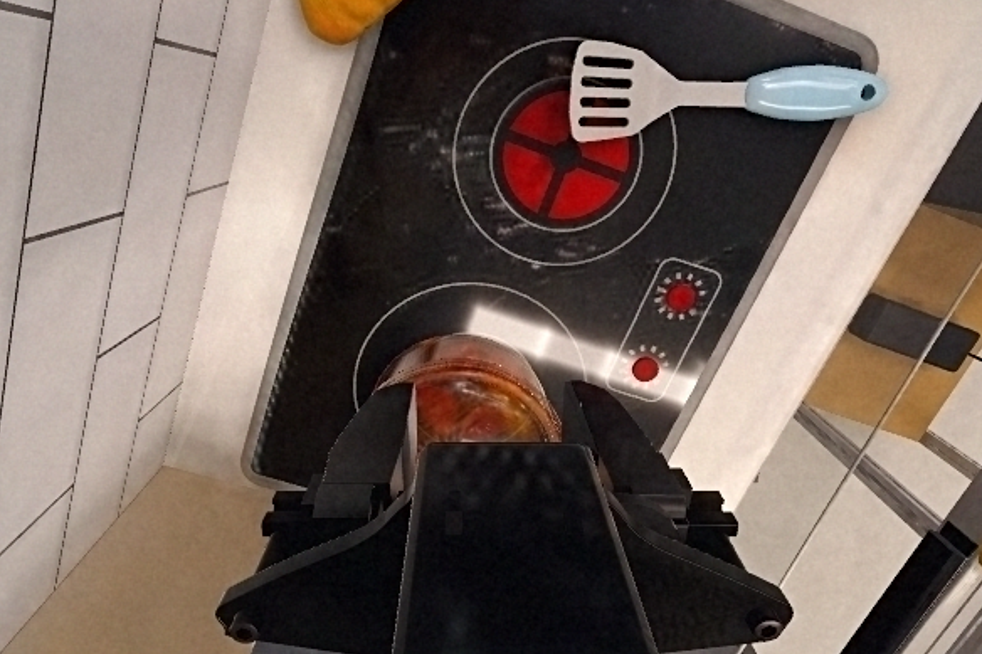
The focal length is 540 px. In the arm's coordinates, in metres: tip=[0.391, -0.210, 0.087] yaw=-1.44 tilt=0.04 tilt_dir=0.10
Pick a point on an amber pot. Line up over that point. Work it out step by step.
Amber pot: pixel (505, 360)
Where the gripper would land: (481, 312)
Error right in the image ≈ 0.009 m
Error up in the image ≈ -0.012 m
Image right, in the arm's axes = (cos(yaw), sin(yaw)) = (cos(-1.44), sin(-1.44)) = (0.130, -0.991)
Image up, in the arm's axes = (-sin(yaw), cos(yaw)) = (0.991, 0.130)
Move = error right × image right + error up × image up = 0.009 × (0.130, -0.991) + (-0.012) × (0.991, 0.130) = (-0.011, -0.010) m
Target = tip + move = (0.391, -0.210) + (-0.011, -0.010) = (0.380, -0.220) m
Length of the move = √((-0.011)² + (-0.010)²) = 0.015 m
Lined up already (within 0.02 m)? 0.015 < 0.02, so yes
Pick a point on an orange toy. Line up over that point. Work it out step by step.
Orange toy: pixel (343, 10)
Where the gripper would land: (481, 312)
Error right in the image ≈ -0.051 m
Error up in the image ≈ 0.121 m
Image right, in the arm's axes = (cos(yaw), sin(yaw)) = (cos(-1.44), sin(-1.44)) = (0.130, -0.991)
Image up, in the arm's axes = (-sin(yaw), cos(yaw)) = (0.991, 0.130)
Move = error right × image right + error up × image up = -0.051 × (0.130, -0.991) + 0.121 × (0.991, 0.130) = (0.113, 0.066) m
Target = tip + move = (0.391, -0.210) + (0.113, 0.066) = (0.504, -0.144) m
Length of the move = √(0.113² + 0.066²) = 0.131 m
Lined up already (within 0.02 m)? 0.131 ≥ 0.02, so no
